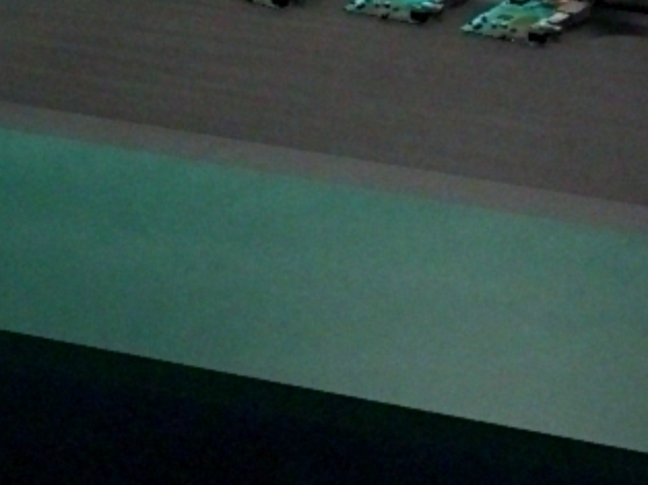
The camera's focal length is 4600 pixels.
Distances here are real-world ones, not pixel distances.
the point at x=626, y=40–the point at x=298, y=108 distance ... 0.3 m.
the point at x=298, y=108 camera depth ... 4.3 m.
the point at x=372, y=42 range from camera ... 4.5 m.
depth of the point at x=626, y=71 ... 4.4 m.
